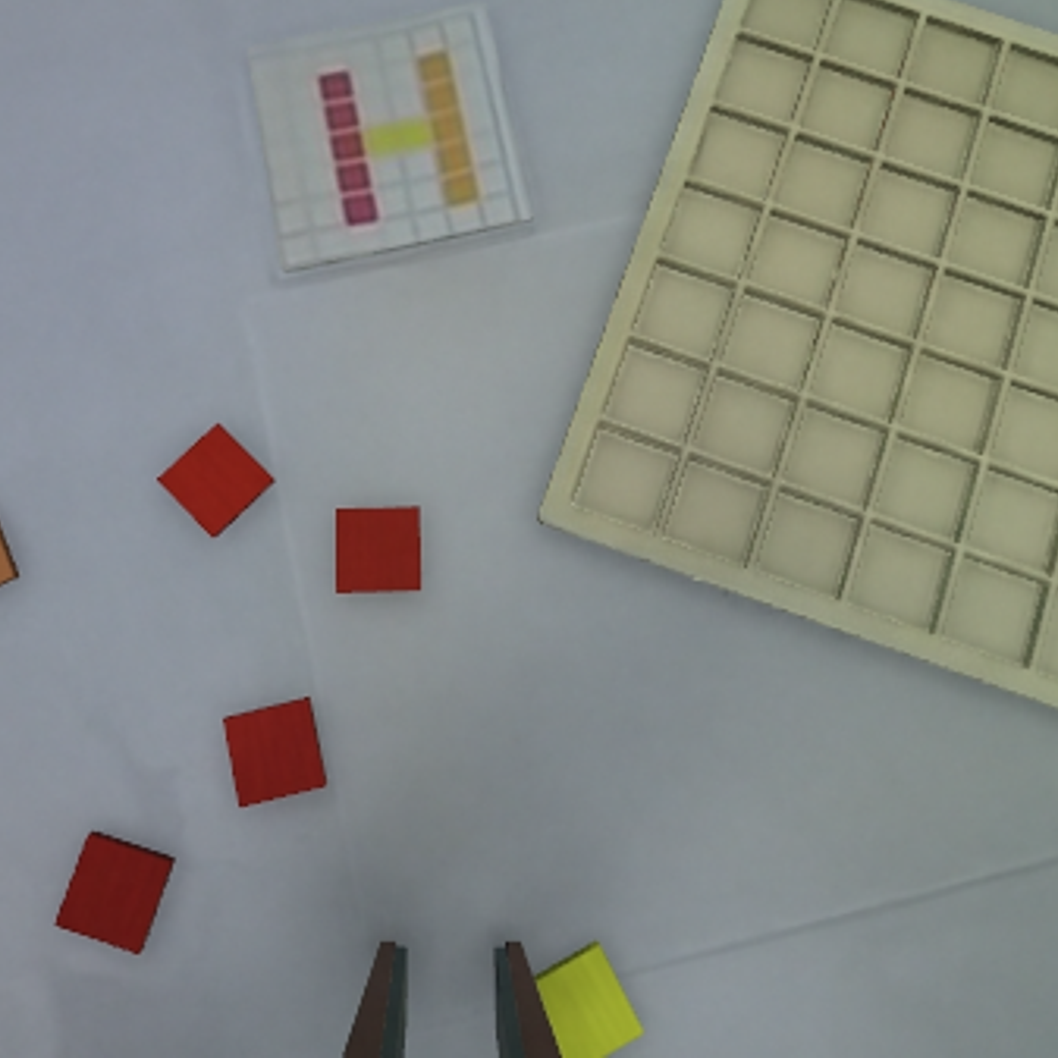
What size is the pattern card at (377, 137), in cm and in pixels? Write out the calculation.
Actual size ≈ 8.5 cm
Edges: (264, 160), (511, 111)
Size in pixels = √((511 - 264)² + (160 - 111)²) = 252 px
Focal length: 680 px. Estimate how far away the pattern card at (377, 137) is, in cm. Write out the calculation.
Distance from the camera = focal length · actual size / size in pixels = 680 · 8.5 / 252 = 22.9 cm
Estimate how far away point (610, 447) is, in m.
0.213
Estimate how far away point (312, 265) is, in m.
0.222
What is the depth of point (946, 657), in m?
0.202
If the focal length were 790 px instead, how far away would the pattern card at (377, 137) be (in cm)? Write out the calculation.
Distance from the camera = focal length · actual size / size in pixels = 790 · 8.5 / 252 = 26.6 cm
